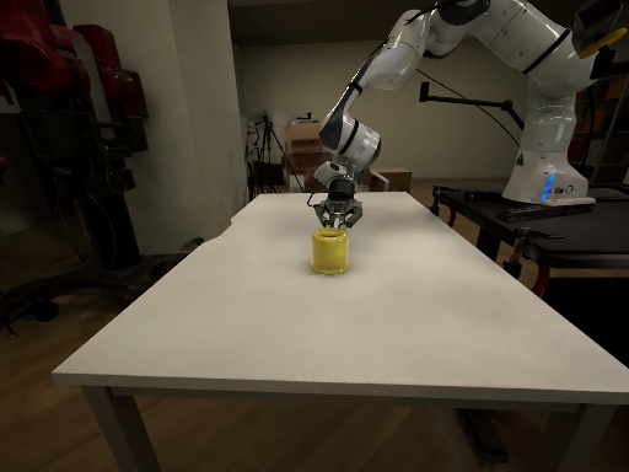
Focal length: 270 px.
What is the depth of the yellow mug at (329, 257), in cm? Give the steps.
Real size: about 11.3 cm
Opposite edges: (329, 227), (329, 274)
Apparent size = 274 - 227 = 47 px
Distance = focal length * real size / apparent size = 270 * 11.3 / 47 = 64.9 cm
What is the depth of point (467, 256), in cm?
69.1
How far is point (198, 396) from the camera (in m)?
0.400
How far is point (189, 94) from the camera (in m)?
1.780
